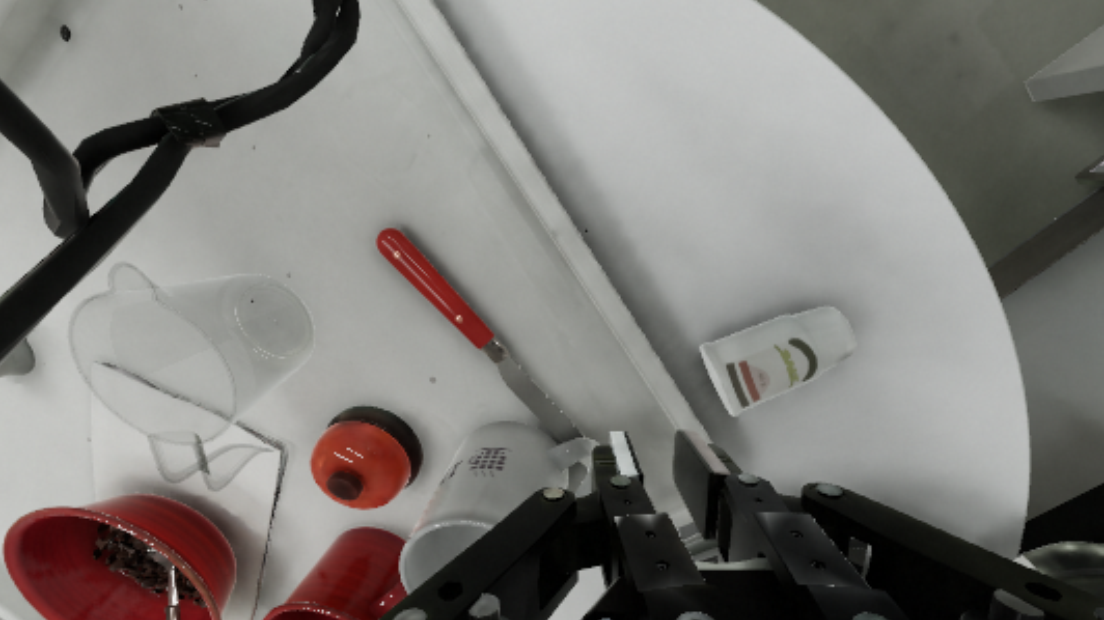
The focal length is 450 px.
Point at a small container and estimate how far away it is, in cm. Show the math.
Pixel: (762, 361)
Edges: (714, 382), (847, 321)
Apparent span = sqrt((847 - 714)^2 + (382 - 321)^2) = 146 px
Actual span ≈ 7.2 cm
Distance from the camera = focal length * actual span / apparent span = 450 * 7.2 / 146 = 22.2 cm
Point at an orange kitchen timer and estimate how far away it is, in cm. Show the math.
Pixel: (357, 463)
Edges: (329, 423), (400, 493)
Apparent span = sqrt((400 - 329)^2 + (493 - 423)^2) = 100 px
Actual span ≈ 6.6 cm
Distance from the camera = focal length * actual span / apparent span = 450 * 6.6 / 100 = 29.7 cm
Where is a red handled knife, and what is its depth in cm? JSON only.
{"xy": [436, 291], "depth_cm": 26.2}
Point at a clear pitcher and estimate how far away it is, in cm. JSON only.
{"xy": [227, 355], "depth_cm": 21.0}
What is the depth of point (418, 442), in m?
0.317
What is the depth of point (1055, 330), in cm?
70.2
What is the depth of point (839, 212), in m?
0.236
